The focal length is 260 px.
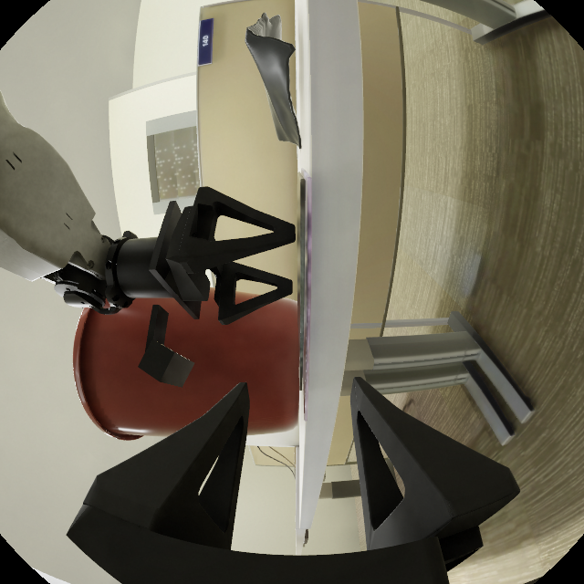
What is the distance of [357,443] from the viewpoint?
0.090 meters

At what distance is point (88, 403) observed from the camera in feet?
0.856

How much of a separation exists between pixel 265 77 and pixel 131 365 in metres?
0.335

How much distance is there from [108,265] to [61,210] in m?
0.068

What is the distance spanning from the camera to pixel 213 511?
0.223ft

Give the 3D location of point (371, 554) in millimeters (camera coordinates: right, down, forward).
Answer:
(13, 42, 25)

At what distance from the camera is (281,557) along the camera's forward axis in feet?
0.085

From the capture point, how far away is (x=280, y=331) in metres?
0.310

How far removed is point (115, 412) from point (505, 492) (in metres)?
0.389

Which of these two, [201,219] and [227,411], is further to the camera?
[201,219]

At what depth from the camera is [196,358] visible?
28.1 centimetres

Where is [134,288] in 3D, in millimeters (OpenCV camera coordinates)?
(-138, -3, 200)

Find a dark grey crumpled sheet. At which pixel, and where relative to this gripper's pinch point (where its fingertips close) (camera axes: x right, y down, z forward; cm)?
(266, 41), offset (-2.2, -23.3, 2.5)

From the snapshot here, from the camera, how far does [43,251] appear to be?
5.32 inches

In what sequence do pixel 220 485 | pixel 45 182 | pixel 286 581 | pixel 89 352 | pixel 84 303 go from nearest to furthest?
pixel 286 581 < pixel 220 485 < pixel 45 182 < pixel 84 303 < pixel 89 352

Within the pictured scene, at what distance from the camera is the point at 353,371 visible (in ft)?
3.138

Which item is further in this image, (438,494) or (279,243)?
(279,243)

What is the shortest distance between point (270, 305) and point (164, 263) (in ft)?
0.606
